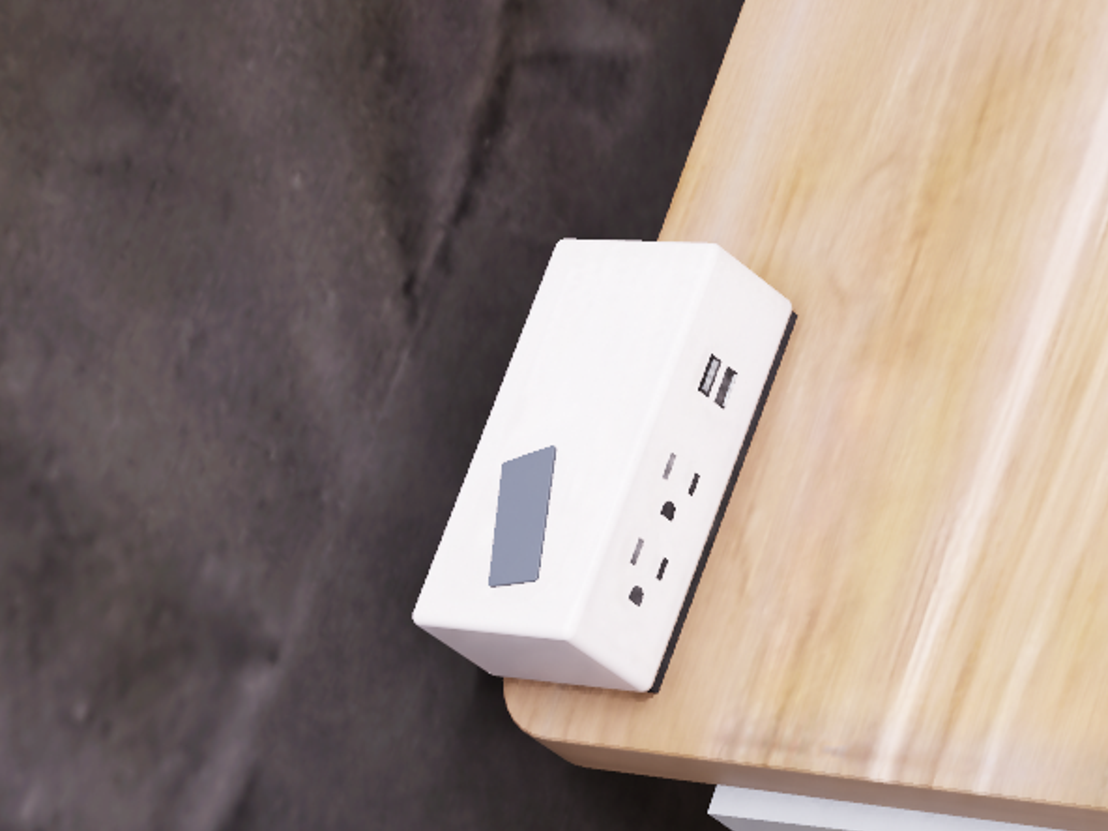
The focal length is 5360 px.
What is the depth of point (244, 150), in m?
1.69
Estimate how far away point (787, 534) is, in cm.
168.4
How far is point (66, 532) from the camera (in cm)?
165.5
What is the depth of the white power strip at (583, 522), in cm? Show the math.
Actual size ≈ 14.7 cm
Edge pixels: (526, 679), (687, 243)
Size in pixels = sqrt((687 - 526)^2 + (679 - 243)^2) = 465 px
Distance = focal length * actual size / size in pixels = 5360 * 14.7 / 465 = 169.4 cm
